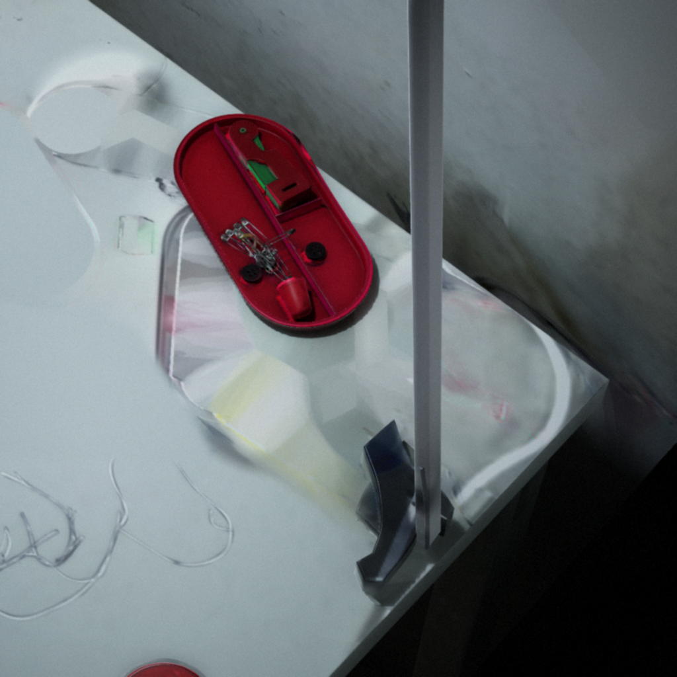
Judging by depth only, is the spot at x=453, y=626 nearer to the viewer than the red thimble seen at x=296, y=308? No.
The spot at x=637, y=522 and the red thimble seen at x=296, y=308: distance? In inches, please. 8.6 in.
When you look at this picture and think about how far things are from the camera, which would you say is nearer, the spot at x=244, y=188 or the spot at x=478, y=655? The spot at x=244, y=188.
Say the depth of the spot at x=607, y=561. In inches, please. 35.2 in.
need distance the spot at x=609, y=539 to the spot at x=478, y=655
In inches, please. 11.9 in.
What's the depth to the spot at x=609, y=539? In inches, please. 35.4 in.
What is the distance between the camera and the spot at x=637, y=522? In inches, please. 35.7 in.
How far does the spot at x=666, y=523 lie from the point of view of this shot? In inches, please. 35.7 in.
